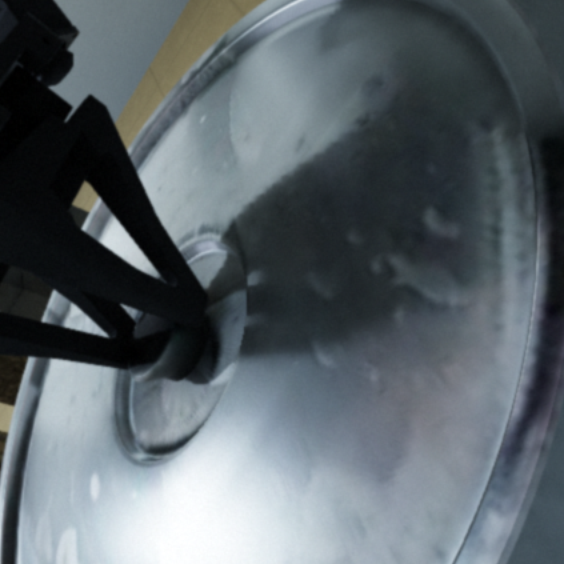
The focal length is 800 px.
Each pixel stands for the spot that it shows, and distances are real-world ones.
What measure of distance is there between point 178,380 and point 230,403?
4.3 centimetres

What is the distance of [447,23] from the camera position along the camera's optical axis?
0.817ft

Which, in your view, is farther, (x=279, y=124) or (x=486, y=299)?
(x=279, y=124)

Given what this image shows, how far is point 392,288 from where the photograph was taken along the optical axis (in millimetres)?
216

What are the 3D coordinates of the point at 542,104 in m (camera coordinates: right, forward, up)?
(0.063, 0.198, 0.043)

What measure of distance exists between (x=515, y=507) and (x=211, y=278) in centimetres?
15.8

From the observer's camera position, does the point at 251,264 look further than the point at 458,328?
Yes

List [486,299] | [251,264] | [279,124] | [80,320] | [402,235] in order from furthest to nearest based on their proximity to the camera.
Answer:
[80,320] → [279,124] → [251,264] → [402,235] → [486,299]

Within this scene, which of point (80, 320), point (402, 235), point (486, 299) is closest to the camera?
point (486, 299)

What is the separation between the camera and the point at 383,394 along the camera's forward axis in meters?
0.205

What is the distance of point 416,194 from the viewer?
225 millimetres

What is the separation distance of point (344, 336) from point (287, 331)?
24 mm

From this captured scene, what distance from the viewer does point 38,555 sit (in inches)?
12.88

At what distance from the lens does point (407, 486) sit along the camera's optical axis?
19.0 cm

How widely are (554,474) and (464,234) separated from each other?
0.277 feet

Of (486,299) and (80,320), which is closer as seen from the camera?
(486,299)

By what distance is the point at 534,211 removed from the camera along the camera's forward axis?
0.640 feet

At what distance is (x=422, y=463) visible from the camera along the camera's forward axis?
19.0 centimetres

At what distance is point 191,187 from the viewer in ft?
1.077

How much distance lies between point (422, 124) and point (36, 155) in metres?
0.112

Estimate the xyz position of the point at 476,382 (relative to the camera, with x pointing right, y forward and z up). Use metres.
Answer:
(0.046, 0.188, -0.023)

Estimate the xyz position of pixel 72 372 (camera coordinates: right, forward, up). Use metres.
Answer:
(-0.096, 0.360, -0.041)

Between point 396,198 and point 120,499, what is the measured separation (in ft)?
0.472
